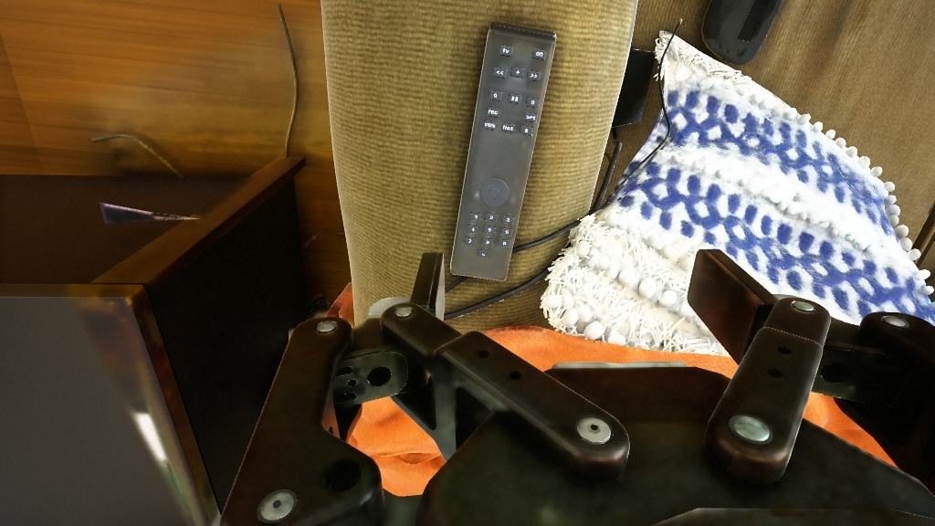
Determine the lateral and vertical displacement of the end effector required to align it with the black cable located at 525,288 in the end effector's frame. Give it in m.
Right by 0.011 m and down by 0.108 m.
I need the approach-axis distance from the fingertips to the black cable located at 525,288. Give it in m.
0.175 m.
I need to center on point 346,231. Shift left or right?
Left.
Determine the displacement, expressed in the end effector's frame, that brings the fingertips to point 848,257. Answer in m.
Right by 0.339 m, down by 0.118 m and forward by 0.258 m.
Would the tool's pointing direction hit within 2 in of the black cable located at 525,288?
No.
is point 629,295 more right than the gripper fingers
Yes.
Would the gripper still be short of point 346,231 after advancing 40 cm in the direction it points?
No.
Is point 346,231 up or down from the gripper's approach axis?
Down.
